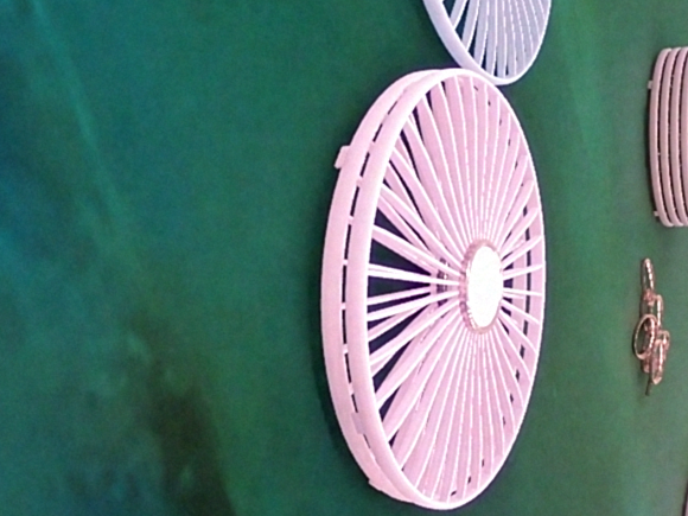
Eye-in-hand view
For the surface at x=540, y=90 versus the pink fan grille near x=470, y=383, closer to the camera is the pink fan grille near x=470, y=383.
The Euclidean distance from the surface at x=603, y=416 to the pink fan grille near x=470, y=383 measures 24.6 cm.
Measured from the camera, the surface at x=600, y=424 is 46.0 cm away.
